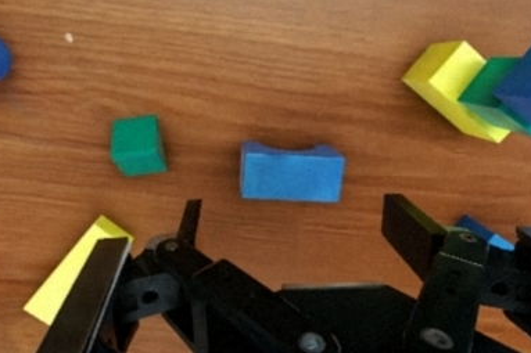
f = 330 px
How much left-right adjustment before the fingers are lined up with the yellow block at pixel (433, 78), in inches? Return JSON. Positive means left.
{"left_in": -3.3}
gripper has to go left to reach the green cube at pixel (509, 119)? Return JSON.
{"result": false}
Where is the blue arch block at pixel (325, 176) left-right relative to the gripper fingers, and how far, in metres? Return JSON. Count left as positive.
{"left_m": -0.028}
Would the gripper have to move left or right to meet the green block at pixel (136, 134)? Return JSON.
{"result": "left"}
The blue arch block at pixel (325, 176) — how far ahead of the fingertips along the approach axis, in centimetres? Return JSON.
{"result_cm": 3.2}
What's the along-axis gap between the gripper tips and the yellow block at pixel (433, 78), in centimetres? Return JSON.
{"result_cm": 3.3}
